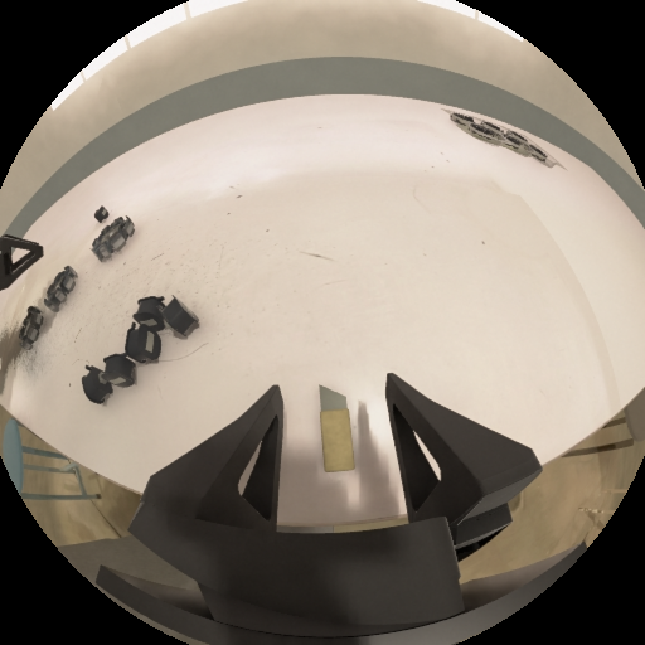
Which one is closer up, the surface at x=402, y=428 or the surface at x=331, y=572?
Going with the surface at x=331, y=572.
Estimate the distance from the camera to the surface at x=426, y=415.
It's about 6.4 centimeters away.
What depth does the camera see the surface at x=170, y=320 at?
I'd estimate 17.0 centimeters.
closer to camera: the surface at x=483, y=427 or the surface at x=257, y=439?
The surface at x=483, y=427 is closer.
7 centimeters — is the surface at x=183, y=493 closer than that to the camera?
yep
